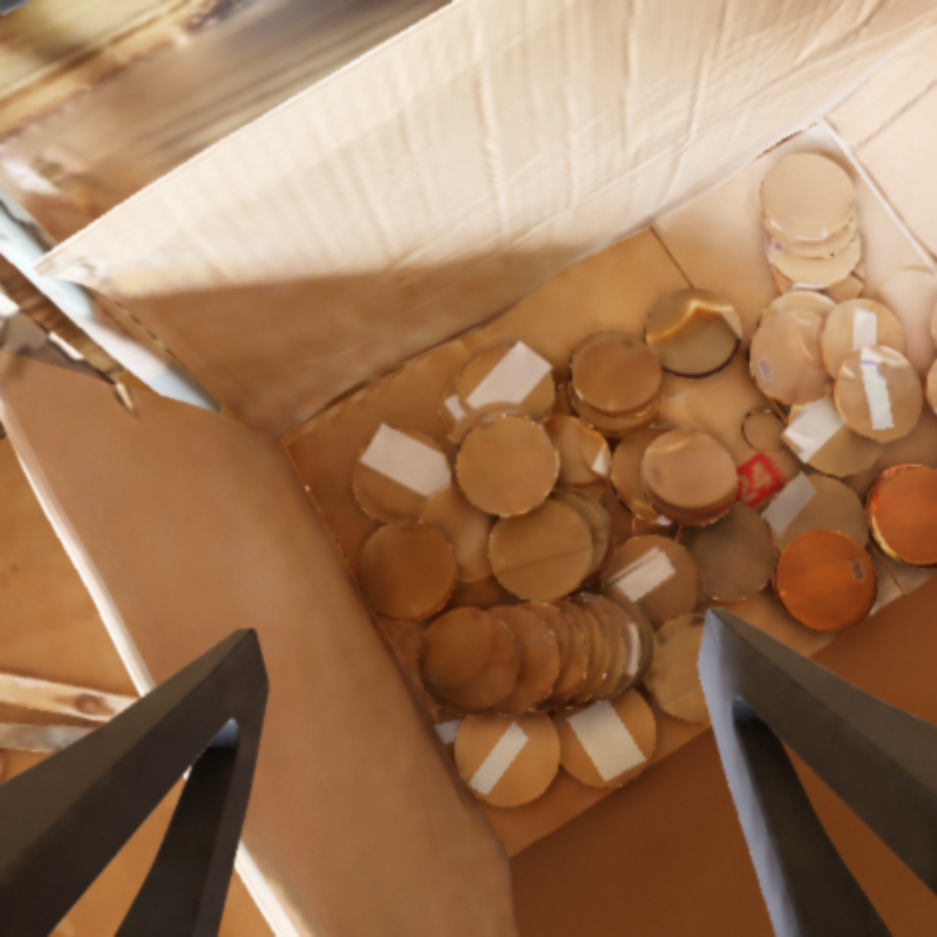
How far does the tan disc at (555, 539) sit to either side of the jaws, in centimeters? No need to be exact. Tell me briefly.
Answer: 4 cm to the right, more or less.
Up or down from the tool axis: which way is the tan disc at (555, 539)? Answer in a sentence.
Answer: For pointing at the tan disc at (555, 539), the required vertical shift in gripper coordinates is down.
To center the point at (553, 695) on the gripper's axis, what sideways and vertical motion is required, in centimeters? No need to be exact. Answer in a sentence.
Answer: Correction is 4 cm to the right and 16 cm down.
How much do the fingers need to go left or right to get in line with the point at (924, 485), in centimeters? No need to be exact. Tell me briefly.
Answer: Maybe 23 cm to the right.
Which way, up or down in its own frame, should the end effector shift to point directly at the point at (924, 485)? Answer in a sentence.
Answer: To aim directly at the point at (924, 485), the end effector must shift, in its own frame, down.
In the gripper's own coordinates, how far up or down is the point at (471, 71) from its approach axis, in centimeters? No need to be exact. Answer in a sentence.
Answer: Jog 9 cm up.
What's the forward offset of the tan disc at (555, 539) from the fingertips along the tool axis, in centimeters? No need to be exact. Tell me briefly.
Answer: The tan disc at (555, 539): 18 cm.
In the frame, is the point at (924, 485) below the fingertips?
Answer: No.
